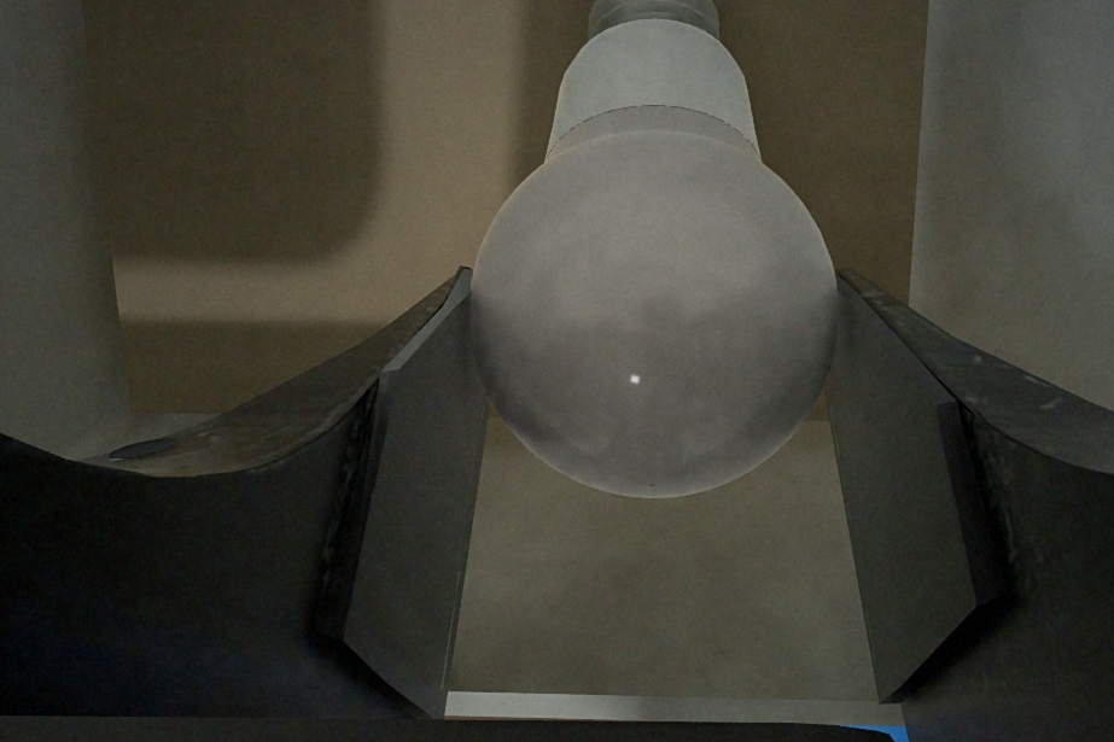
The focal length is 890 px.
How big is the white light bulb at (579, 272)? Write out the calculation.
True size ≈ 4.9 cm
Opposite edges: (470, 324), (782, 178)
Apparent size = √((782 - 470)² + (324 - 178)²) = 344 px
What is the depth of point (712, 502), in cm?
20.8
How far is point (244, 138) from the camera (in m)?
0.217
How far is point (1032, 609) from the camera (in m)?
0.076
